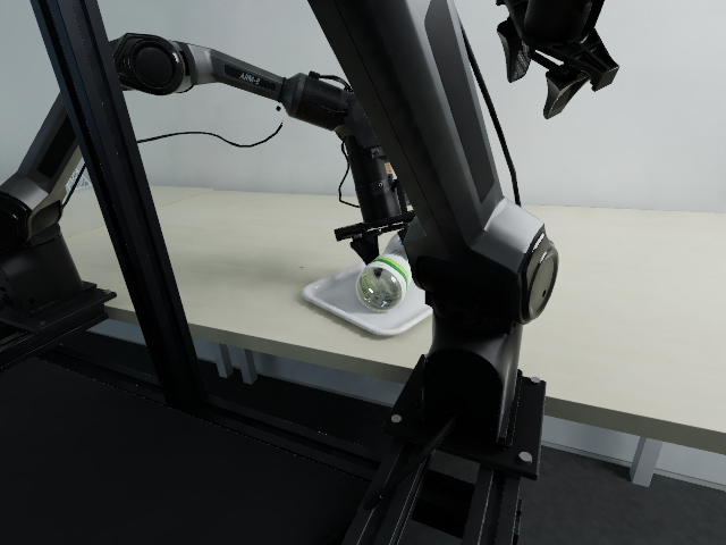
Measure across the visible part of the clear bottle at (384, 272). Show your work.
Actual size ≈ 6.1 cm
Endpoints: (372, 261), (405, 291)
Apparent size = √((405 − 372)² + (291 − 261)²) = 45 px
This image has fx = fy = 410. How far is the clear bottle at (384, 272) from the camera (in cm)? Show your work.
Distance = focal length × actual size / apparent size = 410 × 6.1 / 45 = 55.6 cm
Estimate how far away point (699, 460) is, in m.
1.10
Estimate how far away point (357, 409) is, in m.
1.43
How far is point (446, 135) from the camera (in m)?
0.20
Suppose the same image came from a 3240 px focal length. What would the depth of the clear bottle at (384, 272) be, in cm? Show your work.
Distance = focal length × actual size / apparent size = 3240 × 6.1 / 45 = 439.2 cm
